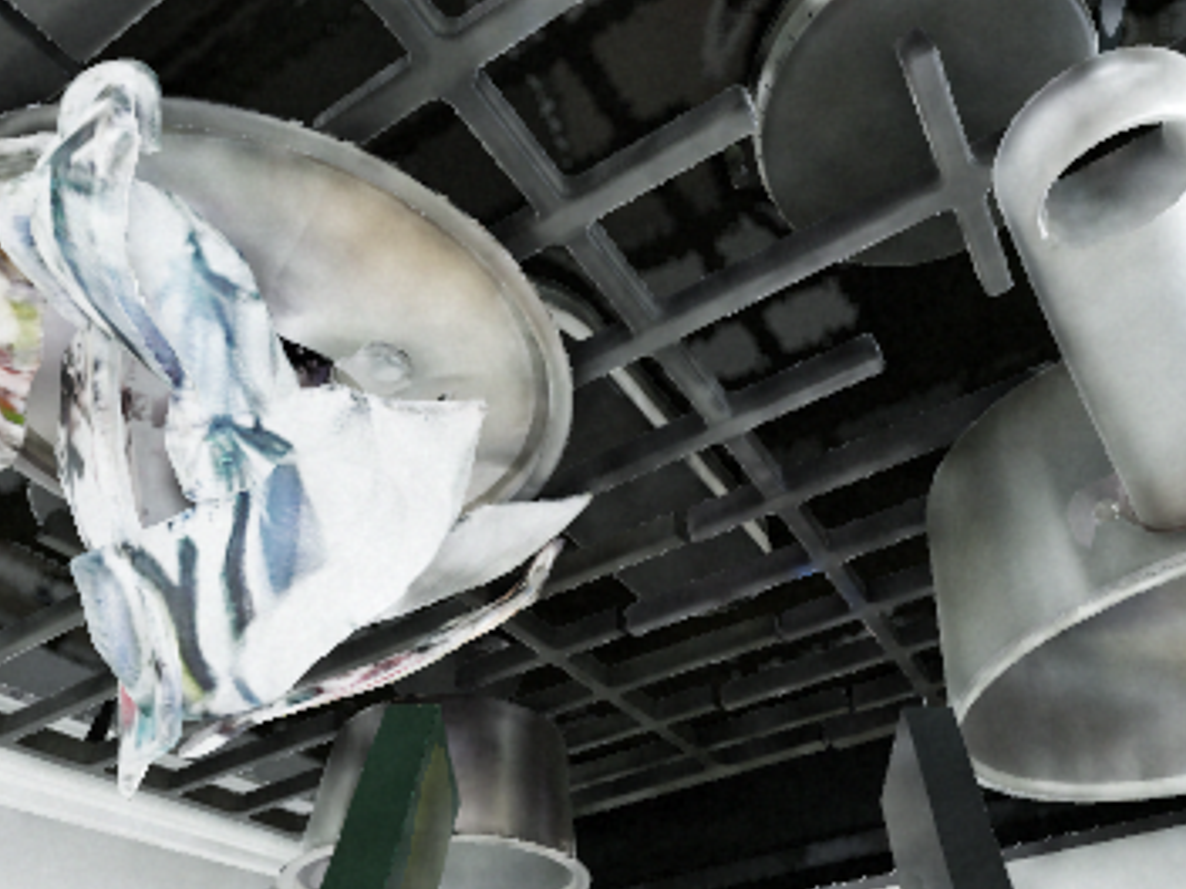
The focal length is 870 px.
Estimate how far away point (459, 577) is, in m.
0.297
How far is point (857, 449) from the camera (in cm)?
34.1
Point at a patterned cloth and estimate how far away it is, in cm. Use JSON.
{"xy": [207, 520], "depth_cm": 20.5}
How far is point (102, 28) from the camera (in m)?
0.200
